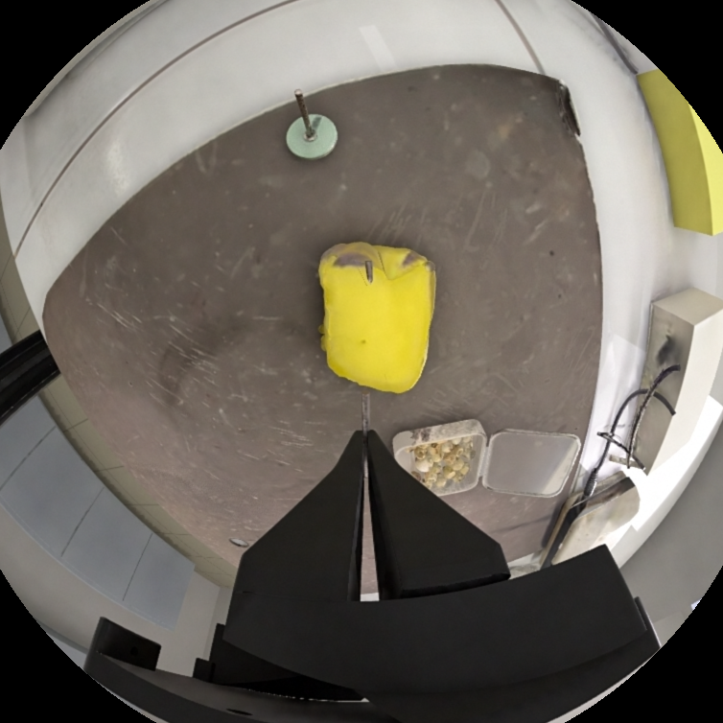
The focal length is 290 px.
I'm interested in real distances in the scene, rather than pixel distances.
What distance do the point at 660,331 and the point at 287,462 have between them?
0.302 m

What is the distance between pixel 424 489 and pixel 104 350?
224 millimetres

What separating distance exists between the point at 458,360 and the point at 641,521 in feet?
2.271

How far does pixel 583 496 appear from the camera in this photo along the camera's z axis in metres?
0.223

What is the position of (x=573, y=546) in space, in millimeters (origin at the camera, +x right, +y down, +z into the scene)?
(235, 205, 209)

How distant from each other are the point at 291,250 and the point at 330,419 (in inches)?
3.95

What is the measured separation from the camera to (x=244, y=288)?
0.135 m

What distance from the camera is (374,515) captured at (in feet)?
0.296

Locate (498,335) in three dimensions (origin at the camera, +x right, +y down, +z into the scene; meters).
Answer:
(0.076, -0.015, 0.147)

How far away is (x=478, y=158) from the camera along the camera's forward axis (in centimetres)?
10.5

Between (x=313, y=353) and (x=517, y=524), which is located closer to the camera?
(x=313, y=353)

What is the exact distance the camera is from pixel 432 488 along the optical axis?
195 millimetres

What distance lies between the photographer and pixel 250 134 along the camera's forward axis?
99 millimetres

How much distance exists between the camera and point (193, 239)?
0.122 m

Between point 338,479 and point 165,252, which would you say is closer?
point 338,479

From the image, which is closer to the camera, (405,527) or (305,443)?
(405,527)

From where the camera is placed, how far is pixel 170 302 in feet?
0.449
